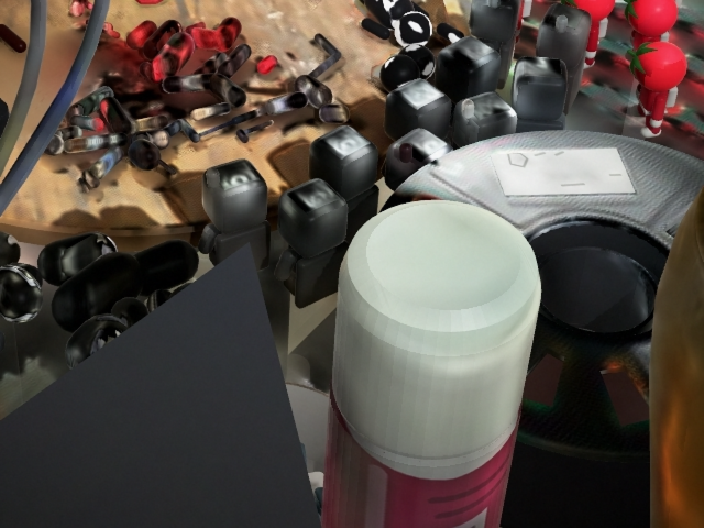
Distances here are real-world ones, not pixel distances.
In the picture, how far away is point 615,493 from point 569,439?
0.065 metres

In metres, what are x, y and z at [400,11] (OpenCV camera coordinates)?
(0.027, -0.137, 0.917)

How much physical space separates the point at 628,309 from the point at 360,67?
221 mm

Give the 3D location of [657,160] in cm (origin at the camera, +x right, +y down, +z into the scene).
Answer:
(14.4, -4.9, 79.5)

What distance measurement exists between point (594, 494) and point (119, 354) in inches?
19.04

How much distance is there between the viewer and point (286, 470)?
246 millimetres

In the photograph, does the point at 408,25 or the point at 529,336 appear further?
the point at 408,25

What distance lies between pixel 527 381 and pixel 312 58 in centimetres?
26.3

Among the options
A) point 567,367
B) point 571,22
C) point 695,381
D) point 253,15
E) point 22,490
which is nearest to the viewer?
point 22,490

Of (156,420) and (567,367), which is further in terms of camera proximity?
(567,367)

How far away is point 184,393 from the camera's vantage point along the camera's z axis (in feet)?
0.839

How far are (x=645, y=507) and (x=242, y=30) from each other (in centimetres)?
36.2

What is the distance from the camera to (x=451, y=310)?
45.3 cm

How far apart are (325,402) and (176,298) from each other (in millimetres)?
426

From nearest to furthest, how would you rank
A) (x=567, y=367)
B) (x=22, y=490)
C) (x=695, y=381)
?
(x=22, y=490)
(x=695, y=381)
(x=567, y=367)

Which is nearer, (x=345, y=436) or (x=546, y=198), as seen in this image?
(x=345, y=436)

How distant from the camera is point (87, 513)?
24.0 centimetres

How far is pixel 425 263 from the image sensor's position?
466 mm

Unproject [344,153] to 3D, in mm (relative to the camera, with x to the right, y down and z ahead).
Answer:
(-3, -51, 787)

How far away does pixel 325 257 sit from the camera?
0.776 meters

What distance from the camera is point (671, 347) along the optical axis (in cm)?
47.9

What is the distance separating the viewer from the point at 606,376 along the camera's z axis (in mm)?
704

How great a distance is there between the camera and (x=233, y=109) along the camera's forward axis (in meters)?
0.872
